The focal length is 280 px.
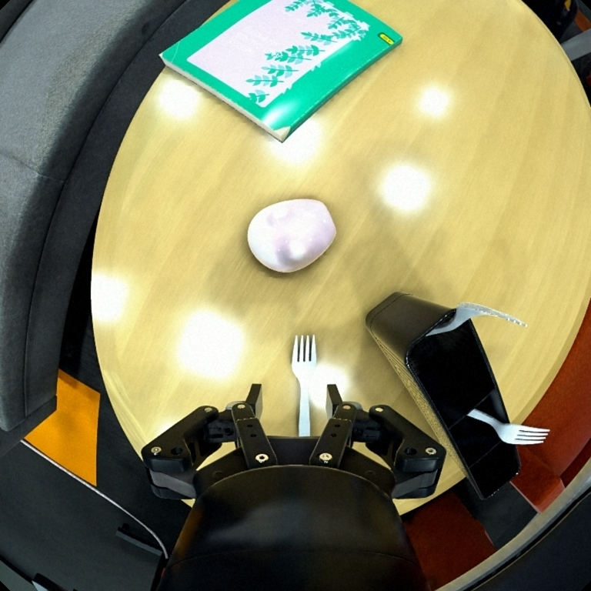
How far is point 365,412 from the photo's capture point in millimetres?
156

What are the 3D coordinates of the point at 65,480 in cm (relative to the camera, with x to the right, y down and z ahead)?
(-120.0, 96.7, 90.1)

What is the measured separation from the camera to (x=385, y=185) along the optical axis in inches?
10.76

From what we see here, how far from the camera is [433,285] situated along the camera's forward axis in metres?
0.292

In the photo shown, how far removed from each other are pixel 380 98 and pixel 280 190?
0.164m

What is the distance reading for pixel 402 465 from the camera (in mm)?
101

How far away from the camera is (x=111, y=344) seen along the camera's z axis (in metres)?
0.276

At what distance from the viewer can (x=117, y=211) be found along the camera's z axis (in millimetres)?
257

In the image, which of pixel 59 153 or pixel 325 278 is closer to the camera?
pixel 325 278

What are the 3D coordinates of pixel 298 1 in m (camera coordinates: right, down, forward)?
(0.003, -0.369, 0.218)

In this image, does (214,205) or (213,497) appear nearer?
(213,497)

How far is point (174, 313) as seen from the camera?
0.277 m

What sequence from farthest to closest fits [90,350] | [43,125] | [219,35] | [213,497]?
[90,350] > [43,125] > [219,35] > [213,497]

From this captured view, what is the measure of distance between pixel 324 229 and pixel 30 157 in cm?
58.6

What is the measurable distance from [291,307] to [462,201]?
0.775 ft

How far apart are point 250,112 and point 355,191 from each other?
0.134 meters

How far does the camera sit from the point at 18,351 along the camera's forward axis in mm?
443
